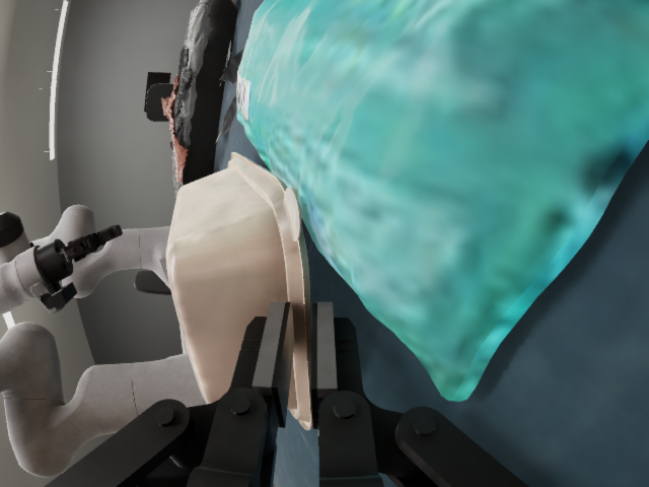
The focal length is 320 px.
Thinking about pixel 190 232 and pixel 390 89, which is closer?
pixel 390 89

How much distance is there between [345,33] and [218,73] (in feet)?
1.233

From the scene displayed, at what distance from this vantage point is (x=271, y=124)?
115 millimetres

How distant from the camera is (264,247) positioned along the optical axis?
11.0 centimetres

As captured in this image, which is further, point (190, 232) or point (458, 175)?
point (190, 232)

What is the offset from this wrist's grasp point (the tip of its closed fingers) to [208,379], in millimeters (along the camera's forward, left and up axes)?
(18, 42, -28)

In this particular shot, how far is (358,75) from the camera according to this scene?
0.064 meters

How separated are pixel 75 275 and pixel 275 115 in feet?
2.777

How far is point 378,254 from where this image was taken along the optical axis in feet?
0.232

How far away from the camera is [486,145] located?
0.156 ft

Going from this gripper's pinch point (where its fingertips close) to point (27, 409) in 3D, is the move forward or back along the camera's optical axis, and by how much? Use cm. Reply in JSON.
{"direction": "forward", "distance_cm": 17.6}

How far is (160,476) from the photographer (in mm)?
64

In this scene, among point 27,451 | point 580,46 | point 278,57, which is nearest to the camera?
point 580,46

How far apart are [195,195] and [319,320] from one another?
121mm

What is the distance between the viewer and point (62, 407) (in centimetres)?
32.2

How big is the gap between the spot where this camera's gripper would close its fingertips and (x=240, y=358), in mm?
25

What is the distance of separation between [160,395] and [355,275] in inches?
17.55

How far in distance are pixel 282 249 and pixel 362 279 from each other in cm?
4.1

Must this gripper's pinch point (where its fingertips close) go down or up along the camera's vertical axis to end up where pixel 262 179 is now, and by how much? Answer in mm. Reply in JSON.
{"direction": "up", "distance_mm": 59}

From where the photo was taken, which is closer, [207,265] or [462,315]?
[462,315]

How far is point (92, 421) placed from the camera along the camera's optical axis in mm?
332

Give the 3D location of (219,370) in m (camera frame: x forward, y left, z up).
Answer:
(0.124, 0.044, -0.053)

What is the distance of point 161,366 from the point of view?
0.423 meters

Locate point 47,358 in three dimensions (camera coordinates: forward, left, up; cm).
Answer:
(34.8, 42.7, -17.7)

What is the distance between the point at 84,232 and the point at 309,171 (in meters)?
0.878

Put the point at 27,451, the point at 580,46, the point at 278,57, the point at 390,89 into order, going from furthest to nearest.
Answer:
the point at 27,451
the point at 278,57
the point at 390,89
the point at 580,46

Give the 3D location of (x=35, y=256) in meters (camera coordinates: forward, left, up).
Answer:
(0.420, 0.519, -0.023)
